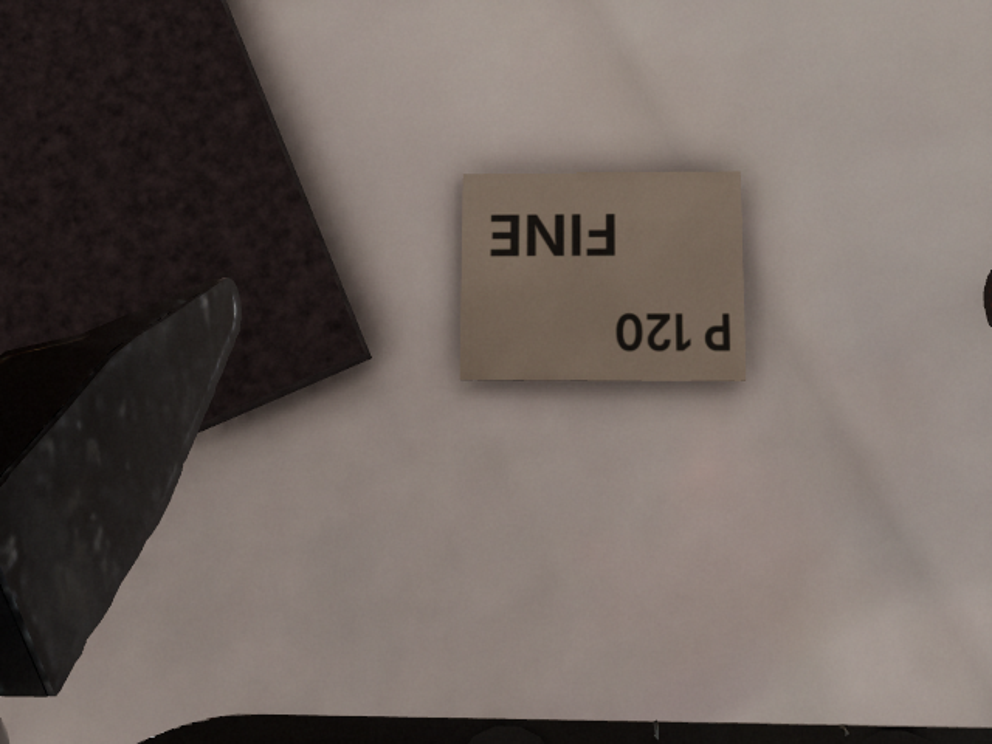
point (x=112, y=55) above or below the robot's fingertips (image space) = above
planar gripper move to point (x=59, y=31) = 11.3 cm to the left, then 1.9 cm up
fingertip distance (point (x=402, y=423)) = 6.9 cm
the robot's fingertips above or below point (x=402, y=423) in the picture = above
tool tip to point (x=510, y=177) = 6.2 cm
